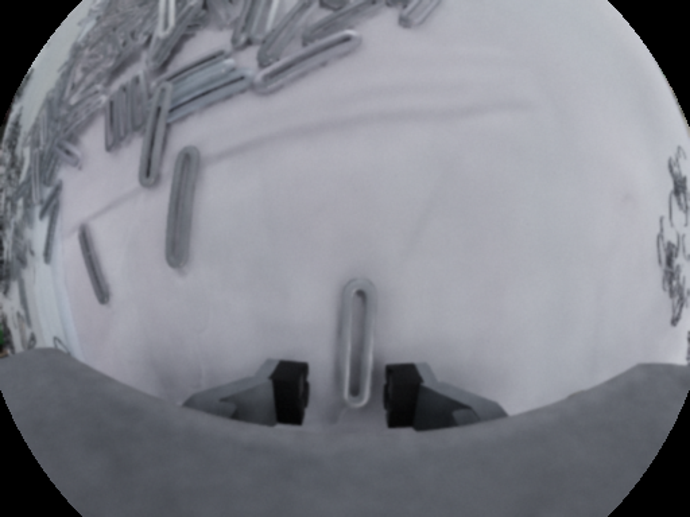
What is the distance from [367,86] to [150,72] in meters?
0.148

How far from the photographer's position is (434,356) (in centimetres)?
10.2

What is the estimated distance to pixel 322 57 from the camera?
93 millimetres

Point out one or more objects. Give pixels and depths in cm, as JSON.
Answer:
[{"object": "single link", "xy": [139, 128], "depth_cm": 9.8}, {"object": "grey oval link", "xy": [360, 283], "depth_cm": 9.7}]

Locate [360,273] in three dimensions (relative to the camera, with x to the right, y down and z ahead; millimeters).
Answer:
(6, 6, 102)

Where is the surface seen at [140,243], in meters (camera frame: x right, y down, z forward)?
(-0.110, -0.008, 0.106)

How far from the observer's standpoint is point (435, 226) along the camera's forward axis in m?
0.100

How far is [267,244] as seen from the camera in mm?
103

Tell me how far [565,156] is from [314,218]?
0.456 ft

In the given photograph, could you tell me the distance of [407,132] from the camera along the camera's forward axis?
98 millimetres

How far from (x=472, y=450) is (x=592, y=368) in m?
0.165

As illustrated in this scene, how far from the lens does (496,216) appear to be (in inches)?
3.86

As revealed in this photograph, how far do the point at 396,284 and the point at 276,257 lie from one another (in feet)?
0.166

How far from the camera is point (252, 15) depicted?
0.089 m

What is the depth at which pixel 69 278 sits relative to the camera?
11.1 cm
